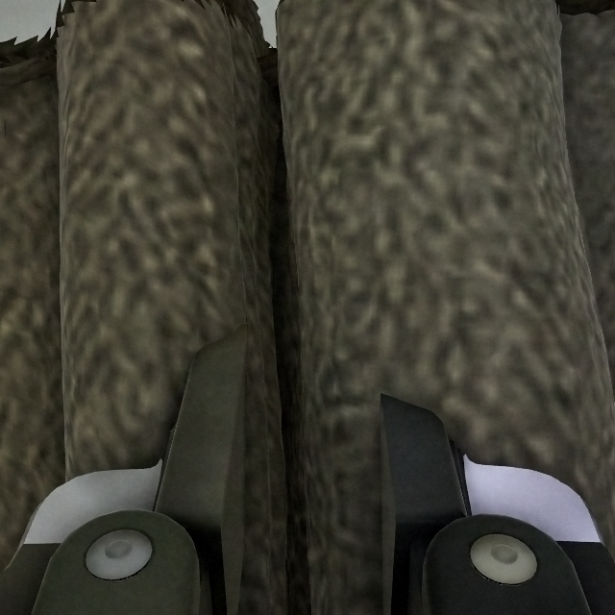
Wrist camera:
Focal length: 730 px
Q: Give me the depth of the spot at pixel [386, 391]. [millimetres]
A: 81
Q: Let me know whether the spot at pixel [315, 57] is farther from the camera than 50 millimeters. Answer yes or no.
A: yes
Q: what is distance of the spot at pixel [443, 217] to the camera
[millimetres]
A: 81
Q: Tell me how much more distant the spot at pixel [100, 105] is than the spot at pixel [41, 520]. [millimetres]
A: 25
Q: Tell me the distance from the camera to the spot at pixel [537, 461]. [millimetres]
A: 77
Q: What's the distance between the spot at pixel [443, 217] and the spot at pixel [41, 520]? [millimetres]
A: 51
